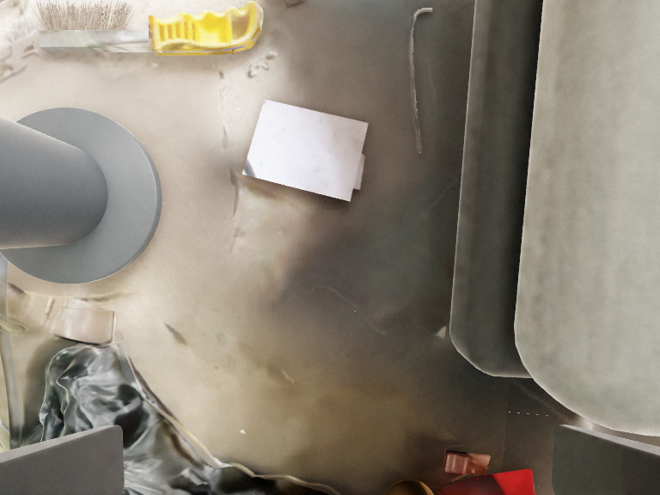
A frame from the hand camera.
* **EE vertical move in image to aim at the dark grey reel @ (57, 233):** up
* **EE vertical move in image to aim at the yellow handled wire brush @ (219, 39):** up
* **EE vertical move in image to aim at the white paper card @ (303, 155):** up
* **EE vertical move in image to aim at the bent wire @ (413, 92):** up
